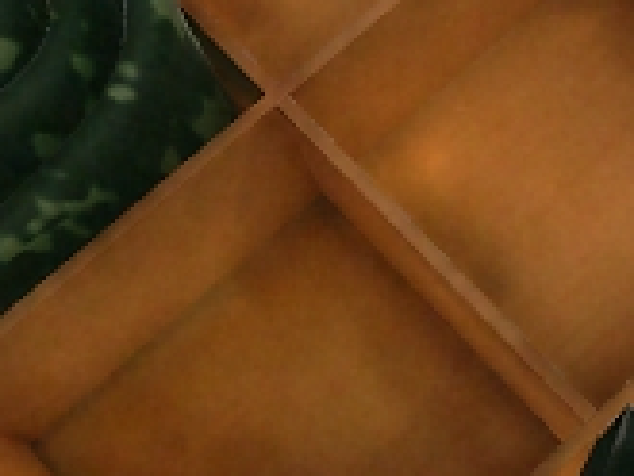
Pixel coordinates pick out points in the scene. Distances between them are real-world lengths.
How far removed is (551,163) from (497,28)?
3.2 centimetres

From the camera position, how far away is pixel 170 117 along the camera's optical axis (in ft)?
0.70

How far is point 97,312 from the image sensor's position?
0.23 meters

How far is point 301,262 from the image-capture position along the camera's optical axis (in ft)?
0.81

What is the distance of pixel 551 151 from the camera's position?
0.24 metres

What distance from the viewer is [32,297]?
0.21 metres

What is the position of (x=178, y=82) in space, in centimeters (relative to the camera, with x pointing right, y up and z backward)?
(-2.4, 2.7, -21.3)

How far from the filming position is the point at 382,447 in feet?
0.76

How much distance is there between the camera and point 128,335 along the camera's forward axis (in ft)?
0.79

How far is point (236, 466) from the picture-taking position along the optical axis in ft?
0.77

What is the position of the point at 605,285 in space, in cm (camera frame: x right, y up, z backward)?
(6.1, -1.0, -23.3)

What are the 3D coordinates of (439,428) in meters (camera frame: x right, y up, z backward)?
(0.025, -0.039, -0.230)

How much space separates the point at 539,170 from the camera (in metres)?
0.24
